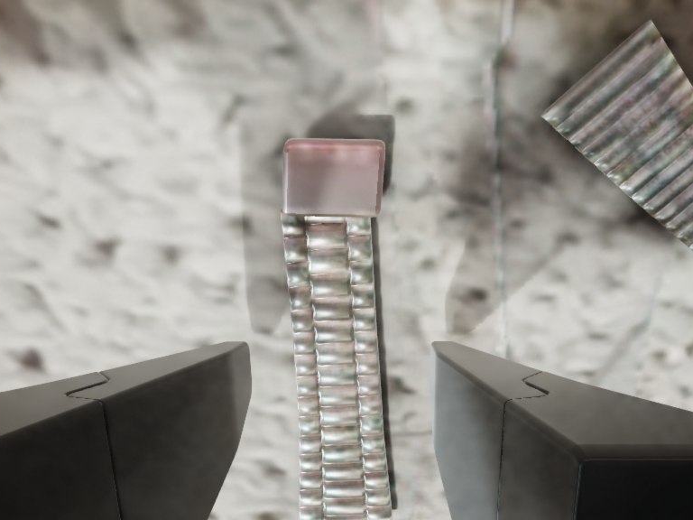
The silver watch band @ (x=640, y=79) appears at a camera distance of 0.107 meters.
In this image, the depth of the spot at (x=227, y=456) is roughly 0.115 meters.
The spot at (x=563, y=403) and the silver watch band @ (x=640, y=79) are 0.060 meters apart.
The spot at (x=166, y=318) lies at roughly 0.136 meters from the camera.
Seen from the camera, the spot at (x=503, y=180) lies at a depth of 0.119 meters.
The spot at (x=503, y=180) lies at a distance from the spot at (x=132, y=437) of about 0.071 meters.
The distance from the camera to the spot at (x=253, y=505) comes out to 0.159 meters.
